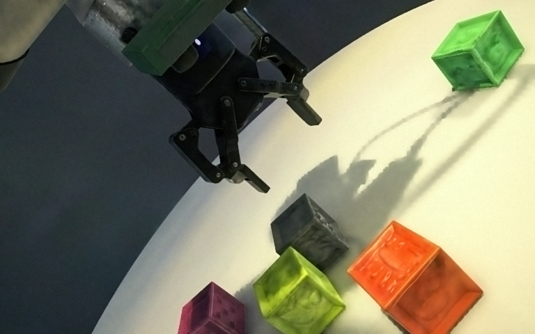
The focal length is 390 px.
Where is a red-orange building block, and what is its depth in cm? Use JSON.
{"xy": [391, 280], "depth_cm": 26.0}
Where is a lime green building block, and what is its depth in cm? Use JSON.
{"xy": [284, 300], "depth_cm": 33.2}
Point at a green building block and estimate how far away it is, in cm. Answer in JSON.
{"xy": [474, 42], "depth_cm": 38.3}
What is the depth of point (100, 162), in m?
1.12
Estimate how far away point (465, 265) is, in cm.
28.9
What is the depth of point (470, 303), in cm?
26.3
